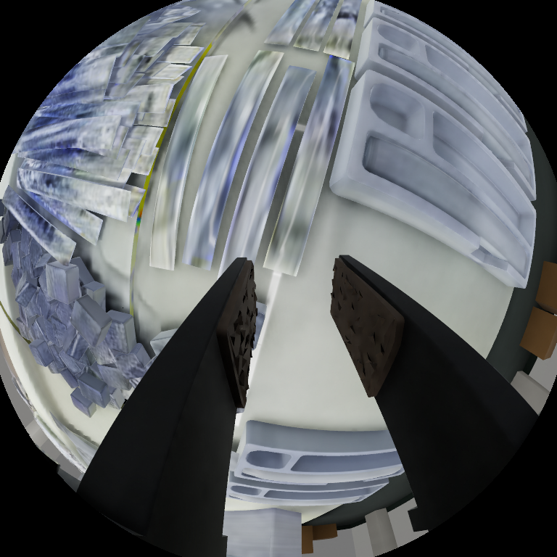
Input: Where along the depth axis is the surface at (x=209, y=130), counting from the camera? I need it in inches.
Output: 4 inches
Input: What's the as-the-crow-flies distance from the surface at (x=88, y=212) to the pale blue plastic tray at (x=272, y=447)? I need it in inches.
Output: 10 inches
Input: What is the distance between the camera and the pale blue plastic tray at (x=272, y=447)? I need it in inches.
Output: 5 inches
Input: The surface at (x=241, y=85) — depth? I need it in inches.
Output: 4 inches
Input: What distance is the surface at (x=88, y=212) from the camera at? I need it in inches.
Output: 4 inches
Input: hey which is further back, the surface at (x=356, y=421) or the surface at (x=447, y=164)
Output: the surface at (x=356, y=421)
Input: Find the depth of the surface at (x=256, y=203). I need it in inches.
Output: 4 inches
